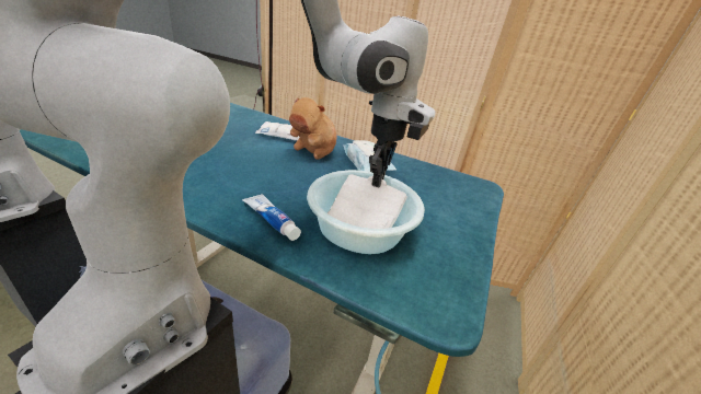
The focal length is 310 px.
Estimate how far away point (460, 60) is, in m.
1.26
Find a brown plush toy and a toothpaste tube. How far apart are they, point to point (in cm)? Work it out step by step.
Brown plush toy: pixel (319, 130), depth ≈ 98.7 cm
Toothpaste tube: pixel (262, 205), depth ≈ 74.1 cm
Difference in the image plane ≈ 25.2 cm
Depth difference = 98.7 - 74.1 = 24.6 cm
Distance = √(difference in the image plane² + depth difference²) = √(25.2² + 24.6²) = 35.2 cm
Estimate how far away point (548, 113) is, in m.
1.18
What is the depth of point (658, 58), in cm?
103.0
